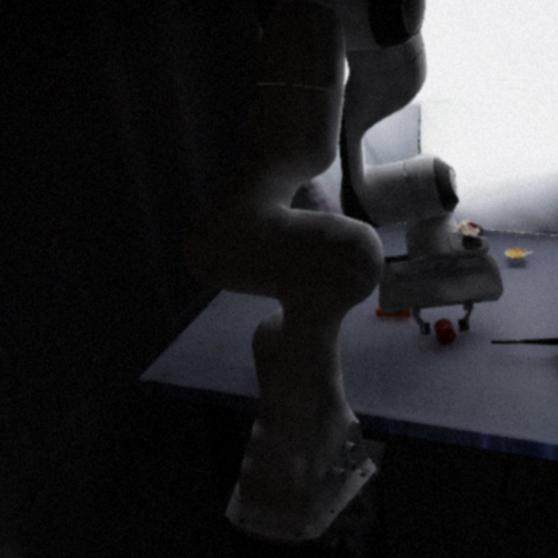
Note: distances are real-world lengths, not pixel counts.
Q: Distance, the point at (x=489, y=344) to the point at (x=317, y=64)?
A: Looks like 0.62 m.
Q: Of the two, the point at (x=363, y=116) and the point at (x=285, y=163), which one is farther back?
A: It's the point at (x=363, y=116).
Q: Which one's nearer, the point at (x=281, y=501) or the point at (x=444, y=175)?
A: The nearer one is the point at (x=281, y=501).
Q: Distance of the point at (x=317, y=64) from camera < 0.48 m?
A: no
